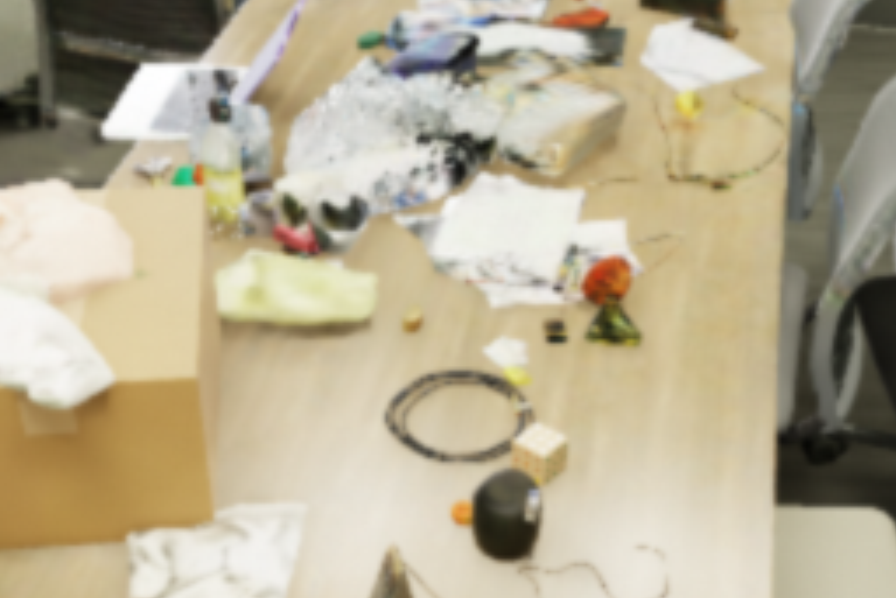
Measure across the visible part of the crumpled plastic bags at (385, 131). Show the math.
True span ≈ 32.6 cm
Endpoints: (312, 106), (483, 164)
Span in the image = √((483 − 312)² + (164 − 106)²) = 181 px
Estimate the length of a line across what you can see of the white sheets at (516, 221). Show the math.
True span ≈ 20.6 cm
Endpoints: (455, 204), (570, 236)
Span in the image = √((570 − 455)² + (236 − 204)²) = 119 px
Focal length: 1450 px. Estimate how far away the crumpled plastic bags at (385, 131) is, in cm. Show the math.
Distance from the camera = focal length × true span ÷ span in the image = 1450 × 32.6 ÷ 181 = 261.2 cm
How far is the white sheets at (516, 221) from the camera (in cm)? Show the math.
Distance from the camera = focal length × true span ÷ span in the image = 1450 × 20.6 ÷ 119 = 251.0 cm
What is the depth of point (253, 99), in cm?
287.8
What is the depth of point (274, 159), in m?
2.69
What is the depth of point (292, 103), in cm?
287.0
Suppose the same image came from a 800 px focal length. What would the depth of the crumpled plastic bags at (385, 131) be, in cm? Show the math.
Distance from the camera = focal length × true span ÷ span in the image = 800 × 32.6 ÷ 181 = 144.1 cm
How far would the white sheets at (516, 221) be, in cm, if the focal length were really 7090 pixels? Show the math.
Distance from the camera = focal length × true span ÷ span in the image = 7090 × 20.6 ÷ 119 = 1227.3 cm
